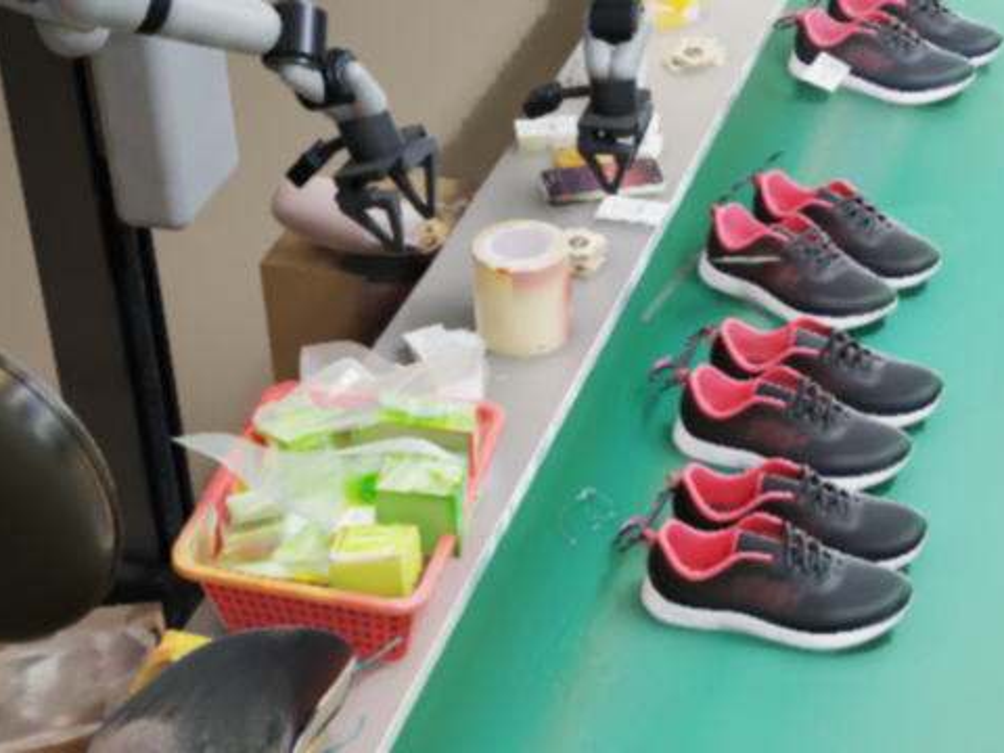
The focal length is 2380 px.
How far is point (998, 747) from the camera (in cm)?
212.8
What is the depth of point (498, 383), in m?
2.613
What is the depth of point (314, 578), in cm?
222.3
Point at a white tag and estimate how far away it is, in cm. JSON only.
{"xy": [639, 212], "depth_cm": 288.5}
